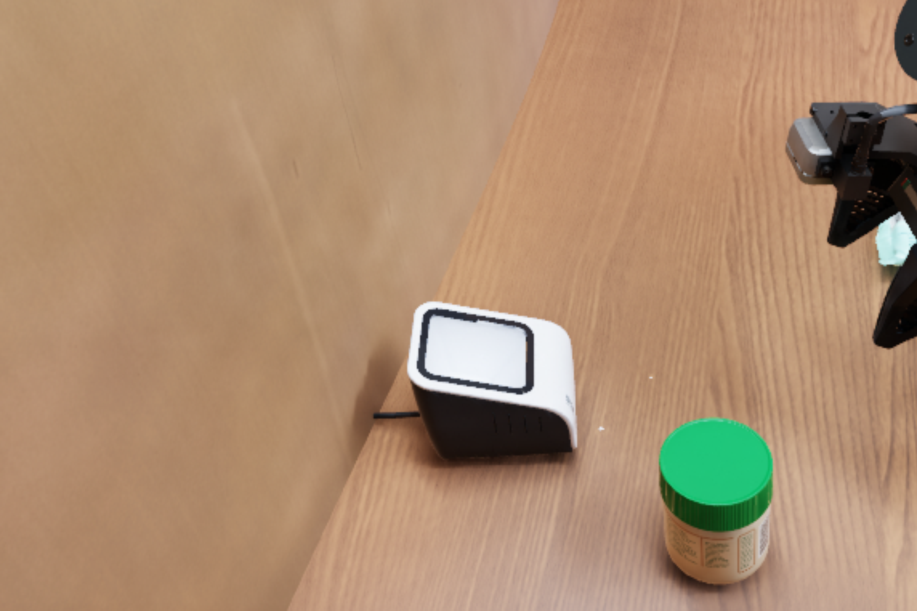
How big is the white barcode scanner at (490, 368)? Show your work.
Real size ≈ 10.3 cm
Edges: (488, 311), (494, 456)
Apparent size = √((494 - 488)² + (456 - 311)²) = 145 px
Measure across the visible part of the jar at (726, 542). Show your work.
Real size ≈ 6.3 cm
Edges: (665, 541), (769, 544)
Apparent size = √((769 - 665)² + (544 - 541)²) = 104 px
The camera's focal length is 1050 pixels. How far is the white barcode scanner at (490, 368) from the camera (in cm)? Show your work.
Depth = focal length · real size / apparent size = 1050 · 10.3 / 145 = 74.6 cm
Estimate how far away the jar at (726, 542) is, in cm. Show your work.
Depth = focal length · real size / apparent size = 1050 · 6.3 / 104 = 63.6 cm
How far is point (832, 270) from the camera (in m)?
0.863
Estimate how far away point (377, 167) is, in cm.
78.9
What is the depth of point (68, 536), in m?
0.483
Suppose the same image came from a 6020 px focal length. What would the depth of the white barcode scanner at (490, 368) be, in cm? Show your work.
Depth = focal length · real size / apparent size = 6020 · 10.3 / 145 = 427.6 cm
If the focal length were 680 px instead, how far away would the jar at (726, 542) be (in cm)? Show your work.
Depth = focal length · real size / apparent size = 680 · 6.3 / 104 = 41.2 cm
